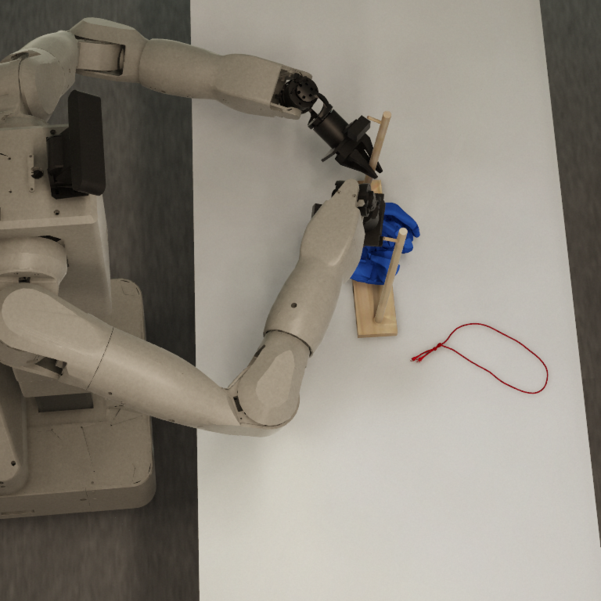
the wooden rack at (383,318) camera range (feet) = 10.2
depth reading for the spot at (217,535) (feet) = 9.7
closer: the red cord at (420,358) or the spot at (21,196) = spot at (21,196)
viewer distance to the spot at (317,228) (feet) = 9.2
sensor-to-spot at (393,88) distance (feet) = 10.9
